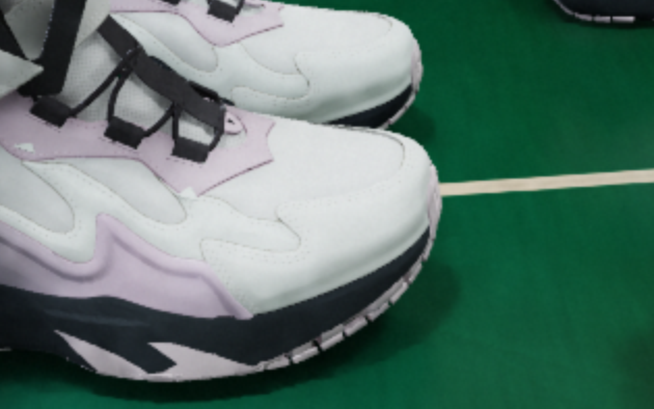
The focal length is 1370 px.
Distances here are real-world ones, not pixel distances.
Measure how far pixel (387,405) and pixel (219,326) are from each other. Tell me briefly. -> Roughly 6.7 cm.
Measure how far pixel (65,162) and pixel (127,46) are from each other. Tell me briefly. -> Roughly 4.7 cm.
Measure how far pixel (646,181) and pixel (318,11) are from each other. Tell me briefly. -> Roughly 16.9 cm.
